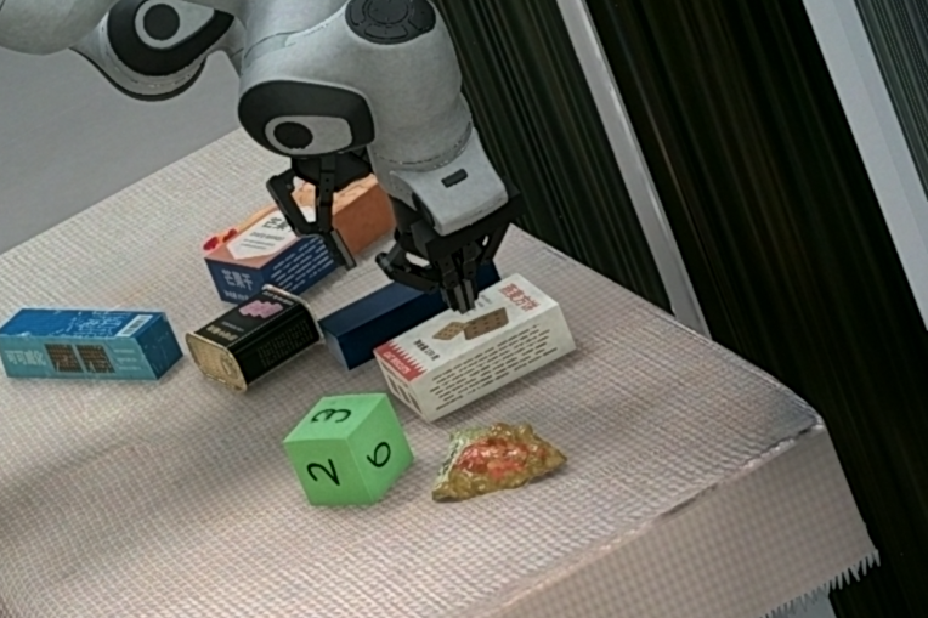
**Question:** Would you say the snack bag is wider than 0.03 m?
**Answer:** yep

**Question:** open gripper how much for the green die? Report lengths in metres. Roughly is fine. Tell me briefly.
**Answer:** Approximately 0.1 m.

